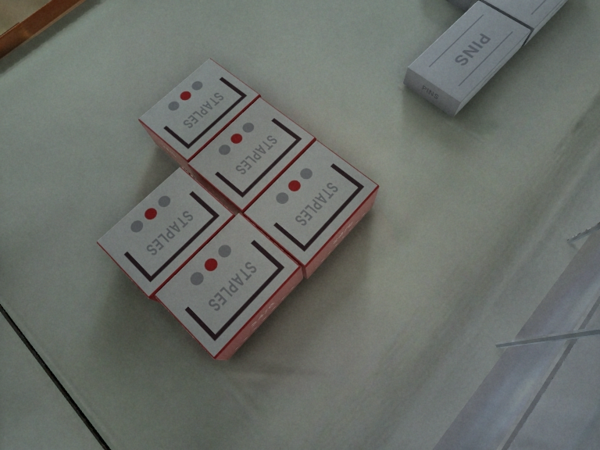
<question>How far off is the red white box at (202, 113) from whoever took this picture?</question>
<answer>20.0 centimeters</answer>
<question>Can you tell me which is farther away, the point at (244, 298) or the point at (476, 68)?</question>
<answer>the point at (476, 68)</answer>
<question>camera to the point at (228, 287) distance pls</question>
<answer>16.8 centimeters</answer>
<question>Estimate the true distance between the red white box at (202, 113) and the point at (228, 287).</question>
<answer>9.3 centimeters</answer>
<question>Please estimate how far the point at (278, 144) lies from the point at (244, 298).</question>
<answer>7.7 centimeters</answer>
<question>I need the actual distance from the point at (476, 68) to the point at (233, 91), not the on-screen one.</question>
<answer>13.5 centimeters</answer>
